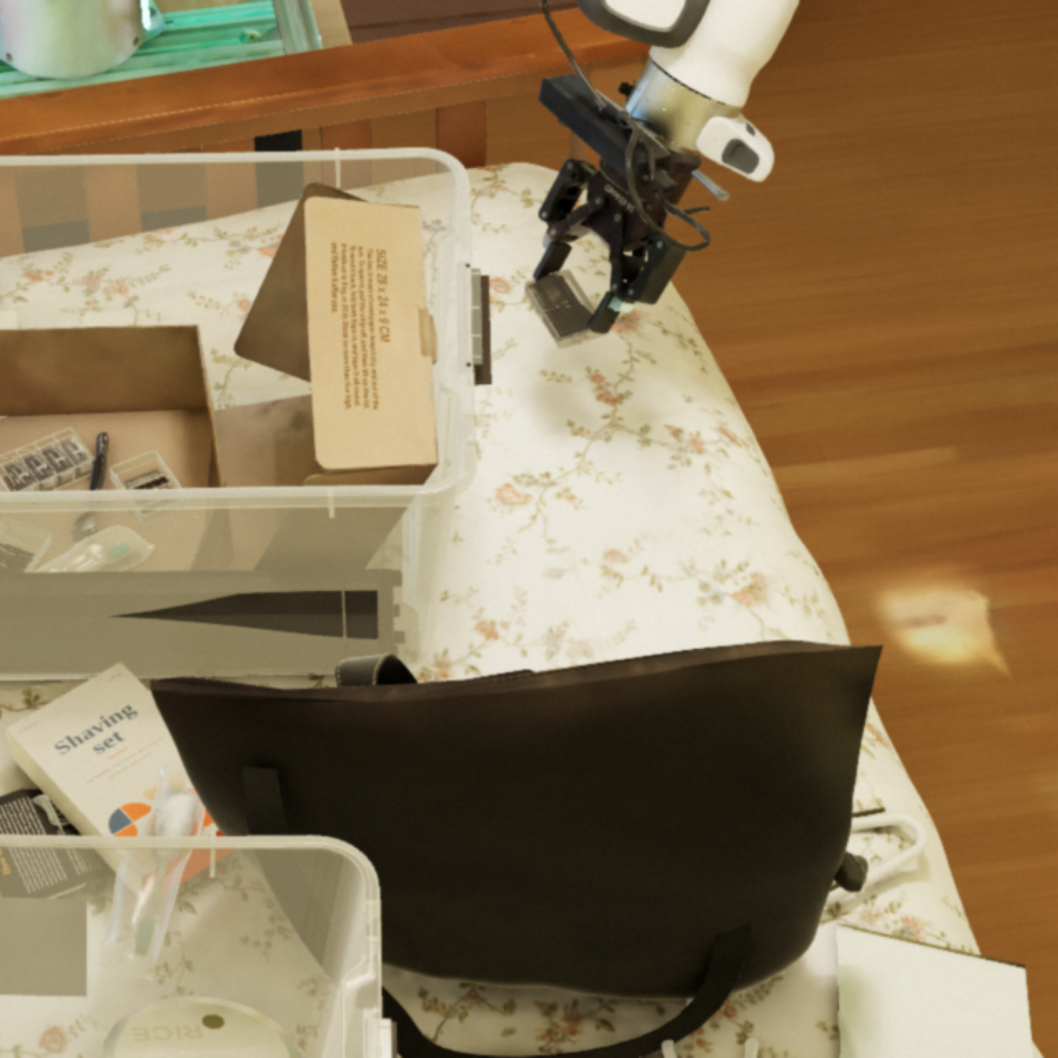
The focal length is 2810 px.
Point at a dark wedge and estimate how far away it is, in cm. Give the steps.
Position in the image: (288, 605)
Opposite edges: (118, 614), (343, 614)
Span in the image = 343 - 118 = 225 px
Physical span: about 17.7 cm
Distance from the camera = focal length * physical span / span in the image = 2810 * 17.7 / 225 = 221.1 cm
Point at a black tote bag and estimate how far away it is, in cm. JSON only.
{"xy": [547, 849], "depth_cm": 191.6}
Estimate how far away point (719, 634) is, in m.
2.304
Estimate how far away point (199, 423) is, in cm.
248.7
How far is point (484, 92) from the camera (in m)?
2.696
